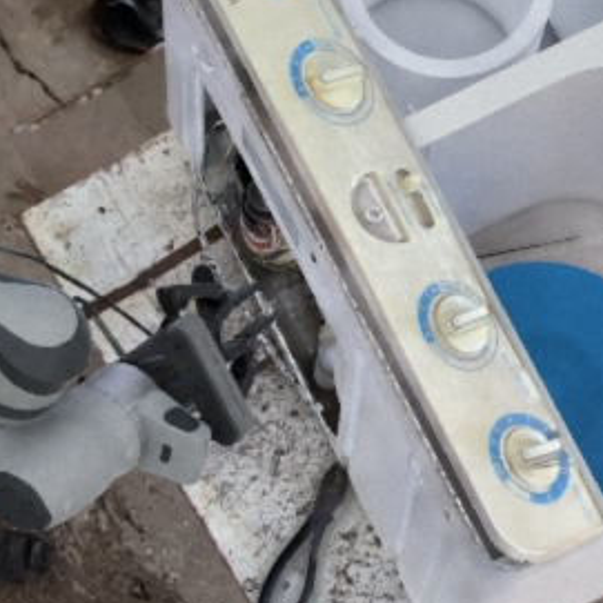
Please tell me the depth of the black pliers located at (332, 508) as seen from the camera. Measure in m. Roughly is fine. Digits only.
4.4
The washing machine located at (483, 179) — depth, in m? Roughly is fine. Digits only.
4.0
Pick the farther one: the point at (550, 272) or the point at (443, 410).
point at (550, 272)
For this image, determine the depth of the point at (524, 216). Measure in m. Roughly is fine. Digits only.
4.3
